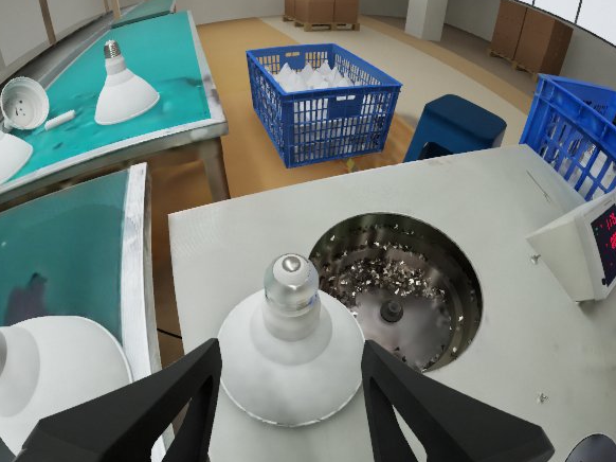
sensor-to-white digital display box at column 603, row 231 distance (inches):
9.6
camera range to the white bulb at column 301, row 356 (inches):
6.7
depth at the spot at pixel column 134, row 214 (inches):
9.4
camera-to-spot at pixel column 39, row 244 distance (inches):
8.3
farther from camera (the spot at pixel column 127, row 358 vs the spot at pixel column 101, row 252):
spot at pixel column 101, row 252
